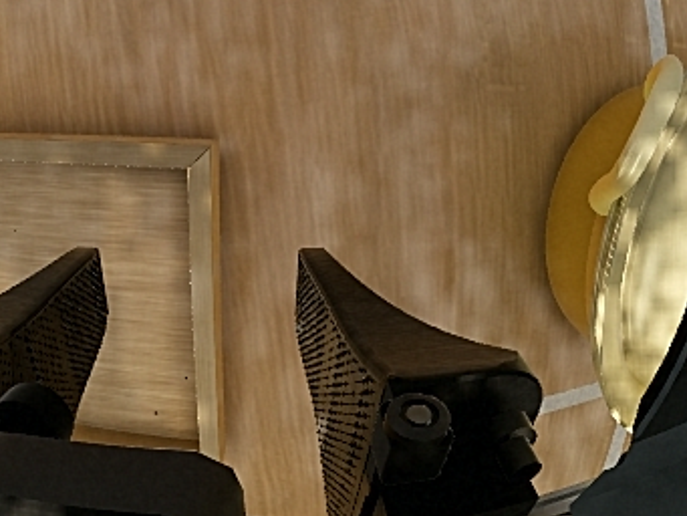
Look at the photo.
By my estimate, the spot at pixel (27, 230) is 182 mm from the camera.
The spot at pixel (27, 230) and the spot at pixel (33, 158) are 42 mm apart.
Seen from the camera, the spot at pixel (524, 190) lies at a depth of 212 mm.
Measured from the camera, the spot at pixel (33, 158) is 157 mm away.
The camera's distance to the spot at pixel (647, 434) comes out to 14 mm.
